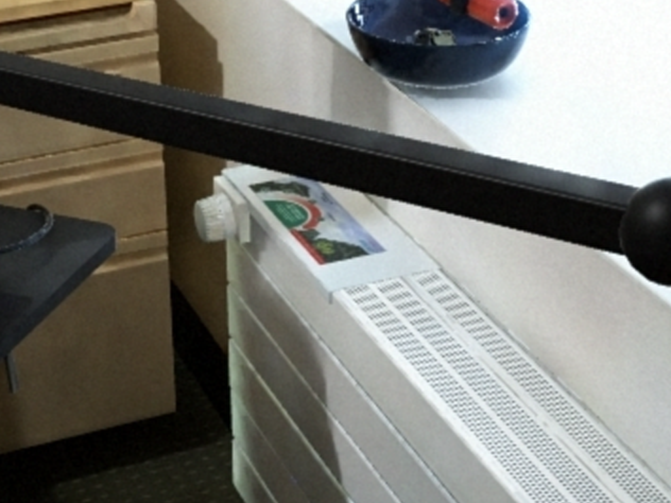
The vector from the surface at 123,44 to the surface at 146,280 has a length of 0.35 metres.
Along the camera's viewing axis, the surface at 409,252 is 1.65 metres out.
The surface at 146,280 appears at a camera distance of 2.19 metres.
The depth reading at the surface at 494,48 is 1.54 metres.
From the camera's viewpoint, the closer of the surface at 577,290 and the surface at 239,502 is the surface at 577,290.
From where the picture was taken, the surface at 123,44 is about 2.02 metres away.
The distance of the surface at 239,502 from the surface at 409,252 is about 0.75 metres.
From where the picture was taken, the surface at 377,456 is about 1.55 metres away.
